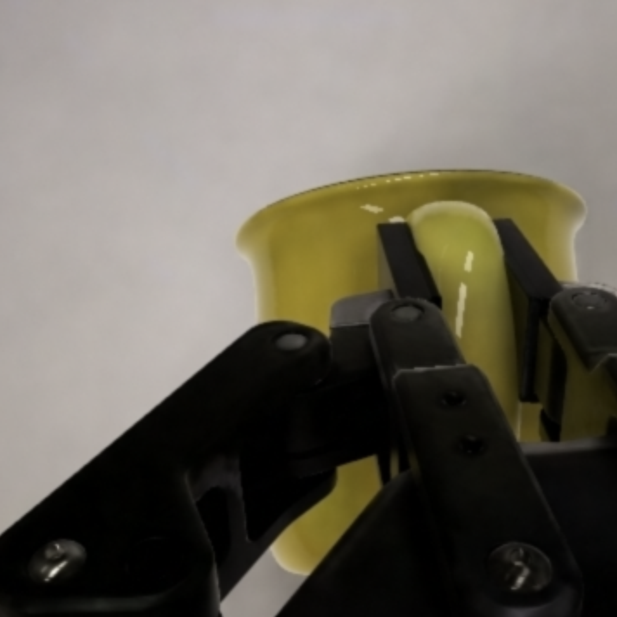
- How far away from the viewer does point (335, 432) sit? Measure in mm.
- 125 mm
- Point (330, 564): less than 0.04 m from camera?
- no
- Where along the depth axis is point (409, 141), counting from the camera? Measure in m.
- 0.310 m
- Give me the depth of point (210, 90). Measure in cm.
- 31.5 cm
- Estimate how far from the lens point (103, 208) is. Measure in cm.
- 30.6 cm
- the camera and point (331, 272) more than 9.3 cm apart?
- yes
